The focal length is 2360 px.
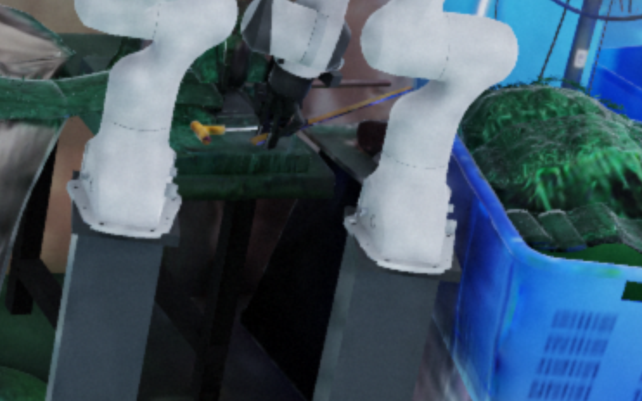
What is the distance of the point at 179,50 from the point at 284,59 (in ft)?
1.459

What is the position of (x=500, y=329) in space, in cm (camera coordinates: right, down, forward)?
(30.5, 21.8, 399.3)

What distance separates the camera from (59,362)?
388.1cm

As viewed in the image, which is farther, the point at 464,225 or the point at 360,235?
the point at 464,225

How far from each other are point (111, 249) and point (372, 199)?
17.04 inches

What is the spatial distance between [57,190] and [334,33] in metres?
1.243

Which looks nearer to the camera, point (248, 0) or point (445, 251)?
point (445, 251)

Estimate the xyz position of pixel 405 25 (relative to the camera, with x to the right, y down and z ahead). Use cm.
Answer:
(13.4, -27.7, 371.9)

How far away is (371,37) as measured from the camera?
12.233 ft

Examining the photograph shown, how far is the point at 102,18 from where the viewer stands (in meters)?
3.657

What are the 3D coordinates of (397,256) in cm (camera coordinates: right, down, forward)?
(12.2, 9.0, 379.0)

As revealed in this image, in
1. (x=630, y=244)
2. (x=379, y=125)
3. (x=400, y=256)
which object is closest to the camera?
(x=400, y=256)

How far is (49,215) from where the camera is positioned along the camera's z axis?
5.065 metres

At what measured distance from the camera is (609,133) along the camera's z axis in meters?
4.203

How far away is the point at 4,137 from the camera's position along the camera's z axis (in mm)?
4414

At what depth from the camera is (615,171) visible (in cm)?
417.7

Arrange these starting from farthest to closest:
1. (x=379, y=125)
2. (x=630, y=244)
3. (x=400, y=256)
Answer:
(x=379, y=125), (x=630, y=244), (x=400, y=256)

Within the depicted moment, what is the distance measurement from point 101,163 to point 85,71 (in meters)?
0.780

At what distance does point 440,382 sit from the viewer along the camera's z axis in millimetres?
4397

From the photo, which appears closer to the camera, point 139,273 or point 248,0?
point 139,273

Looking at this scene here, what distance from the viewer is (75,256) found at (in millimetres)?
3803

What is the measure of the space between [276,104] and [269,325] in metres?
0.932

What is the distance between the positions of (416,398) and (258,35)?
3.008ft
